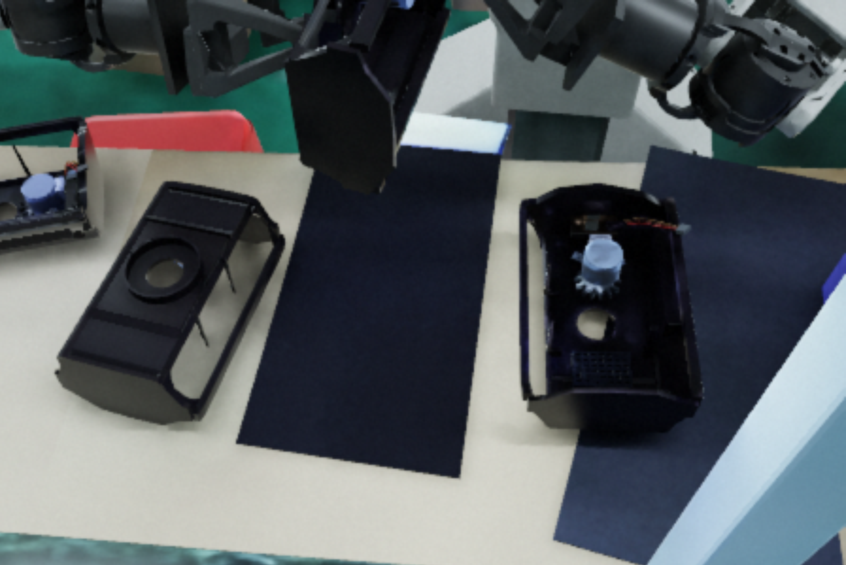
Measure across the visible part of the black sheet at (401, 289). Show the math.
True size ≈ 16.6 cm
Endpoints: (285, 272), (483, 301)
Size in the image = √((483 − 285)² + (301 − 272)²) = 200 px
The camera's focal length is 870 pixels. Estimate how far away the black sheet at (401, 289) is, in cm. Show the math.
Distance from the camera = focal length × true size ÷ size in the image = 870 × 16.6 ÷ 200 = 72.2 cm
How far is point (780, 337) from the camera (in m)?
0.668
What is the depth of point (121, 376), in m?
0.618
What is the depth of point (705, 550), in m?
0.406
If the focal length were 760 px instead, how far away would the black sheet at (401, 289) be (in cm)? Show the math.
Distance from the camera = focal length × true size ÷ size in the image = 760 × 16.6 ÷ 200 = 63.1 cm
